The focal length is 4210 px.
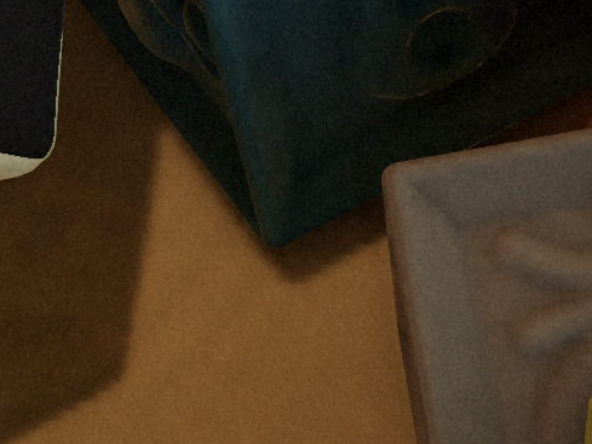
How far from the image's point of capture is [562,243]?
43.9 centimetres

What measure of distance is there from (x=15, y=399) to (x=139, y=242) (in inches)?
1.04

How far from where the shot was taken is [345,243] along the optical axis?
512 millimetres

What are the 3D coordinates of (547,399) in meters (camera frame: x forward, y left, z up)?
(0.432, -0.026, -0.018)

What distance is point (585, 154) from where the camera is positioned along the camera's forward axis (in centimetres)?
43.8

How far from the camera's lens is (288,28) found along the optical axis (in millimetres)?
486

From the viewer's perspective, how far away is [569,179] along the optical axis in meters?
0.44

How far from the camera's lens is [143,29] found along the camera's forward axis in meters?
0.51

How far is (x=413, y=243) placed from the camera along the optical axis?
1.429 ft

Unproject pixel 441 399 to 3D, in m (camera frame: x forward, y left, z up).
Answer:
(0.430, -0.015, -0.018)

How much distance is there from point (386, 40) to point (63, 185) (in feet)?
0.17

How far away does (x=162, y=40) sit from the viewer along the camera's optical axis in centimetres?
51.0

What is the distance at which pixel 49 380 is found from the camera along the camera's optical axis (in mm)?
505

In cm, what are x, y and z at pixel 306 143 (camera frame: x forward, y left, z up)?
(50.5, -0.1, 0.9)
